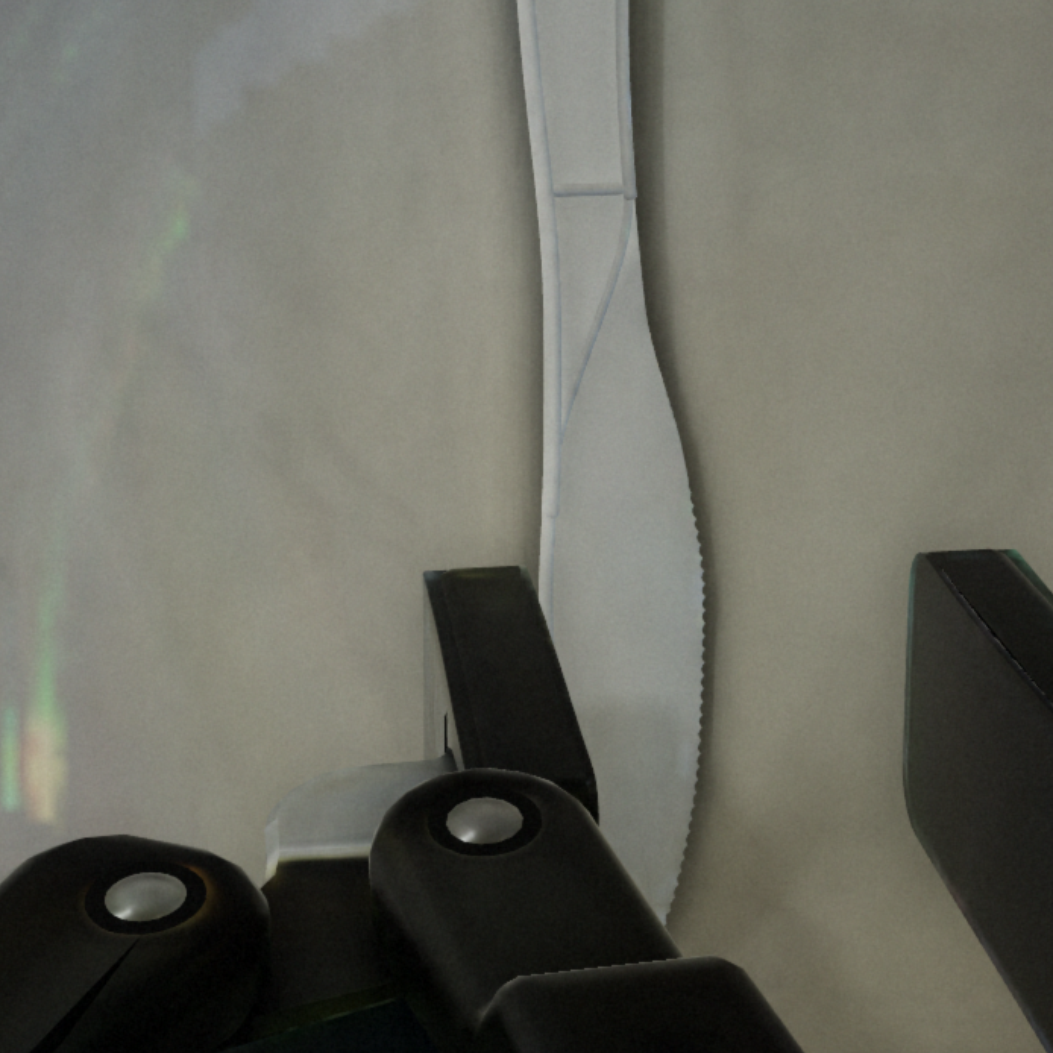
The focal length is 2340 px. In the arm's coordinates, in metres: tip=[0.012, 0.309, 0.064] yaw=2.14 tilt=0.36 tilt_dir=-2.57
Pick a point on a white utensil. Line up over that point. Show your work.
White utensil: at (607, 634)
Spot straight below the gripper: (622, 648)
Gap right in the picture ~ -0.001 m
Gap up in the picture ~ 0.002 m
Picture right, in the arm's axes = (cos(yaw), sin(yaw)) = (cos(2.14), sin(2.14)) = (-0.539, 0.842)
Picture up, in the arm's axes = (-sin(yaw), cos(yaw)) = (-0.842, -0.539)
Move = gap right * picture right + gap up * picture up = -0.001 * (-0.539, 0.842) + 0.002 * (-0.842, -0.539) = (-0.001, -0.002) m
Goal = tip + move = (0.012, 0.309) + (-0.001, -0.002) = (0.011, 0.307) m
Length of the move = sqrt((-0.001)**2 + (-0.002)**2) = 0.002 m
Already lined up (within 0.02 m)? 0.002 < 0.02, so yes
